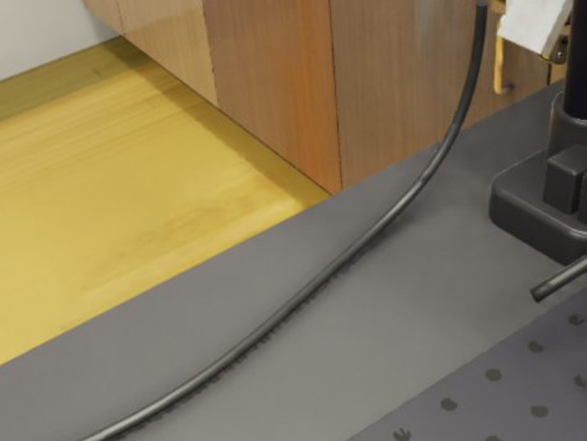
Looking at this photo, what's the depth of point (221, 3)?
1.72 metres.
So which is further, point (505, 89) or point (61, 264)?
Point (61, 264).
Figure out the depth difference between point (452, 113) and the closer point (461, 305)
0.82 metres.
